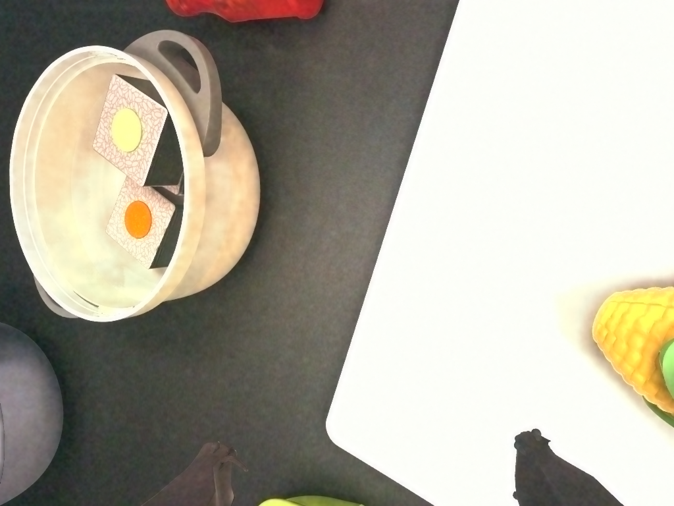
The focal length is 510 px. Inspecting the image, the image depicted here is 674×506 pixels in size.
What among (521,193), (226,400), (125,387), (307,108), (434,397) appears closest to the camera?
(521,193)

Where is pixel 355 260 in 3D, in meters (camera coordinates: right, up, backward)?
(0.008, -0.003, -0.227)

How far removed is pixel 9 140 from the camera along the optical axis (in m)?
0.345

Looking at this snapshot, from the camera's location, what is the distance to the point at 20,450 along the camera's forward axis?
29.1 cm

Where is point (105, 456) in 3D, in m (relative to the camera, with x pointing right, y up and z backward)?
(-0.145, -0.127, -0.322)

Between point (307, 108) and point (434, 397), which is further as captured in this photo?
point (307, 108)

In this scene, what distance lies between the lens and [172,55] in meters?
0.213

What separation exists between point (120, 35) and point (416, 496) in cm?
28.2

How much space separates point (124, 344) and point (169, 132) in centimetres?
14.8

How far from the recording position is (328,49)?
0.226m

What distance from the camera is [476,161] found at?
19.3 cm

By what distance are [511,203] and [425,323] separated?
57 mm

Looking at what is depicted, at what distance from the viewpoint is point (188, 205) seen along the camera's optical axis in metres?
0.192

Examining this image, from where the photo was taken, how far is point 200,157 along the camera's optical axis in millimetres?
197

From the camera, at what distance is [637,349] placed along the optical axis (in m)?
0.144

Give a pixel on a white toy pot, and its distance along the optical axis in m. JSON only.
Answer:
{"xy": [100, 281], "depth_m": 0.259}

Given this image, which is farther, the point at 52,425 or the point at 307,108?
the point at 52,425

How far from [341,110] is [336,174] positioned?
0.028 metres
